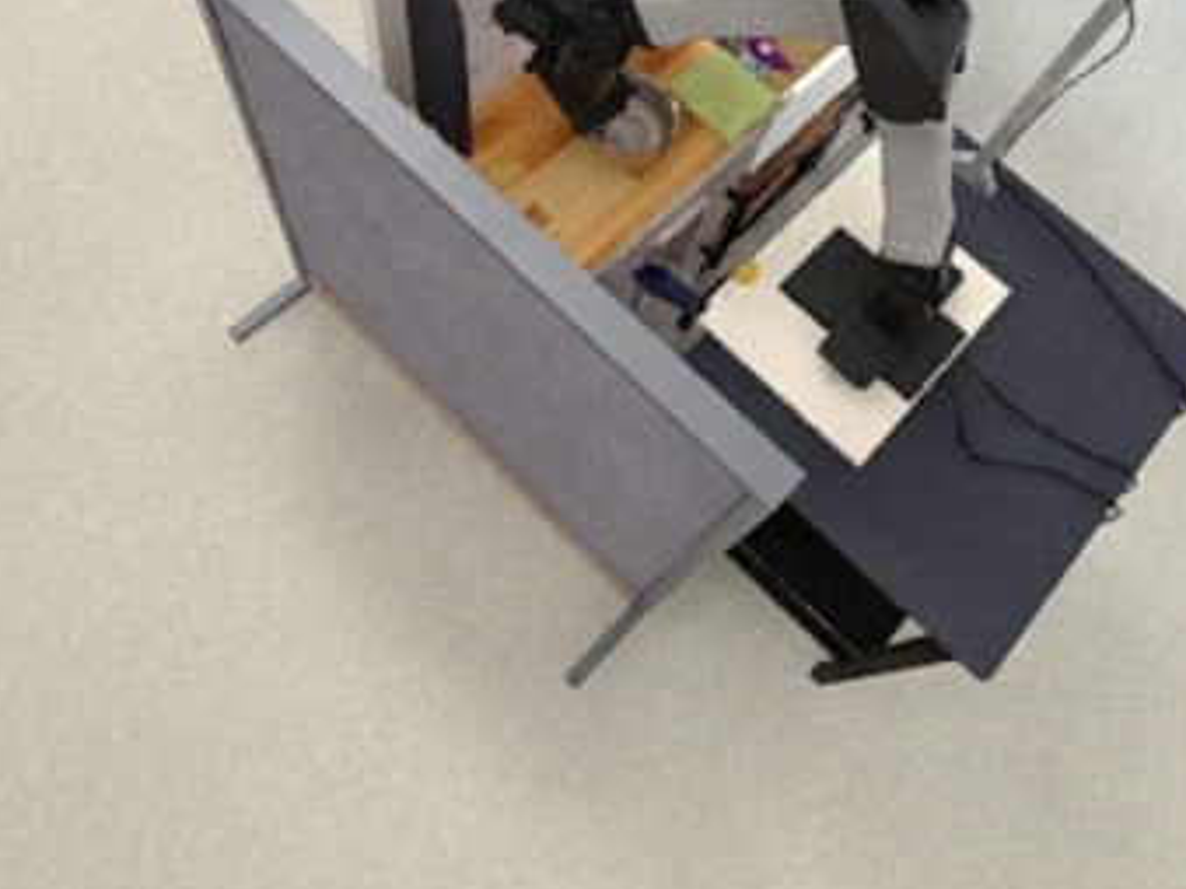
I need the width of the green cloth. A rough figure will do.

Around 4 inches

